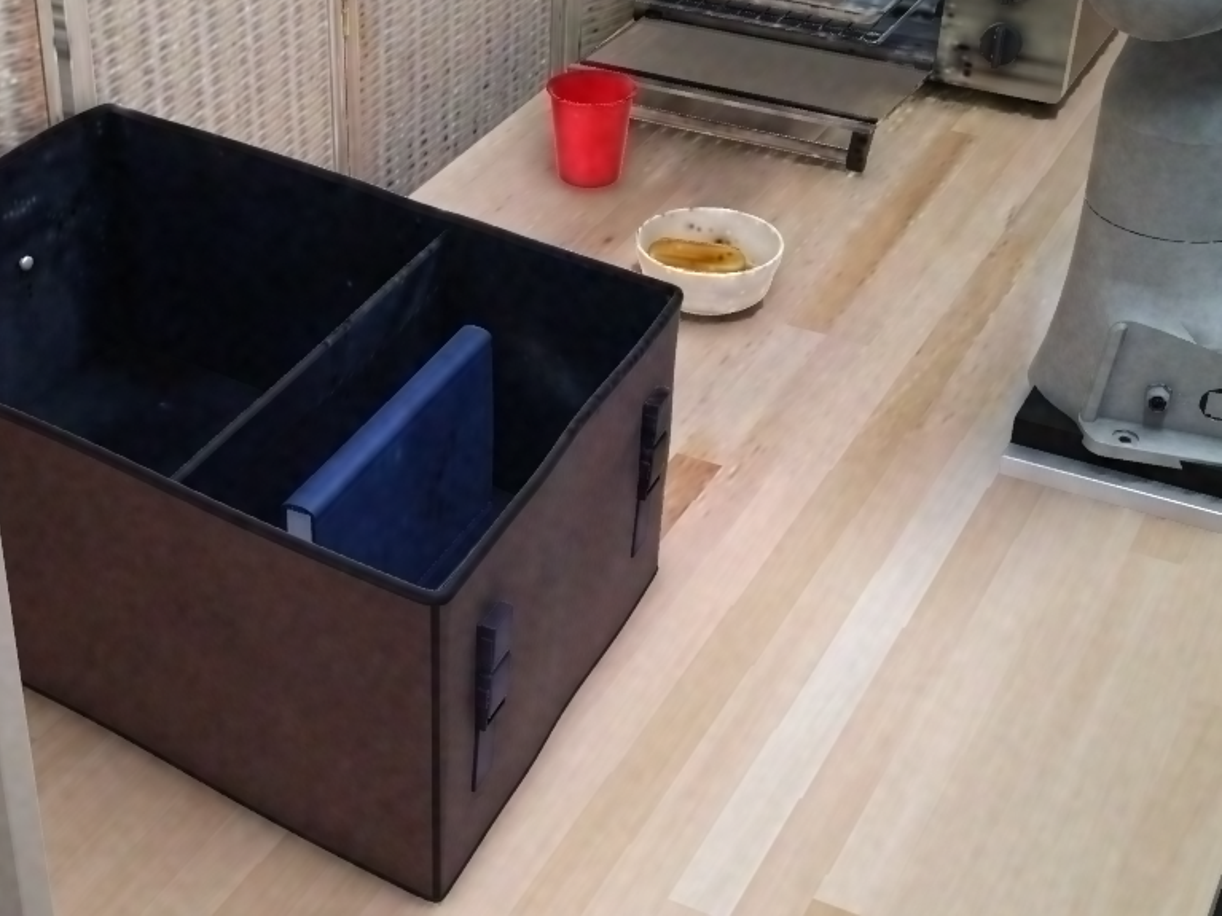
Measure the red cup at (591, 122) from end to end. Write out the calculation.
Physical span ≈ 10.4 cm
Endpoints: (591, 68), (591, 187)
Span in the image = 187 - 68 = 119 px
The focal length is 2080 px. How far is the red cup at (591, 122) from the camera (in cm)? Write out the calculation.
Distance = focal length * physical span / span in the image = 2080 * 10.4 / 119 = 181.8 cm
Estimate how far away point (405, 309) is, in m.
1.258
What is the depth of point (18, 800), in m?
0.617
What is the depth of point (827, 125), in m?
1.780
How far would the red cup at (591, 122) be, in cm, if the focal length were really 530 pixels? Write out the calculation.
Distance = focal length * physical span / span in the image = 530 * 10.4 / 119 = 46.3 cm
